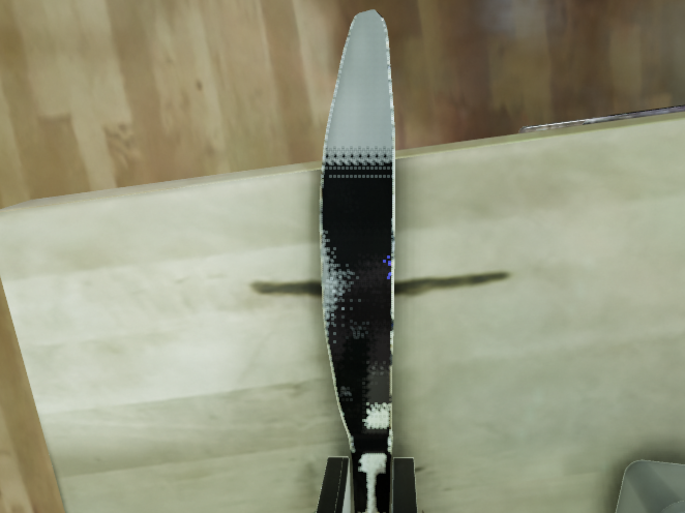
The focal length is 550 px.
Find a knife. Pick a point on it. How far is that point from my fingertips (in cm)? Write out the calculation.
Where the fingertips would meet: at (371, 484), depth: about 17.9 cm
Knife: at (353, 298), depth: about 16.6 cm
Ahead = object depth - fingertip depth = 16.6 - 17.9 = -1.3 cm
Right of the fingertips: about -0.5 cm
Down from the fingertips: about -6.1 cm
Straight-line distance = sqrt(ahead^2 + right^2 + down^2) = sqrt((-1.3)^2 + (-0.5)^2 + (-6.1)^2) = 6.3 cm
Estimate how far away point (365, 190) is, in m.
0.161
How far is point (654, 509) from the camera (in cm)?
16.2
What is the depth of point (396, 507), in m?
0.150
